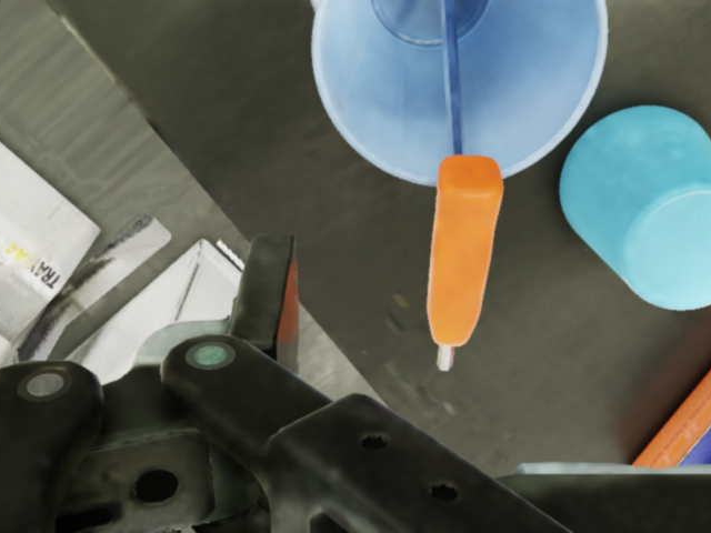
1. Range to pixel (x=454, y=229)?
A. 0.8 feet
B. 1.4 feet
A
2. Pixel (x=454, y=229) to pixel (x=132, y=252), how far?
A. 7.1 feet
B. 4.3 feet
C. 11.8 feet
B
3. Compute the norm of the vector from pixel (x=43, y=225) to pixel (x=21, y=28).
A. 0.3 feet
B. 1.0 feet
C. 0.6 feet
B
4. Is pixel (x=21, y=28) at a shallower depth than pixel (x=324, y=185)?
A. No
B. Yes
A
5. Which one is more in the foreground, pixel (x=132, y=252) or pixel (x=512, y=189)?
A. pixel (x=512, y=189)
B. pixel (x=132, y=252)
A
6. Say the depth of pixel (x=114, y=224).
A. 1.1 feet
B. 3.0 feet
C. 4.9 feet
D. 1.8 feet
C
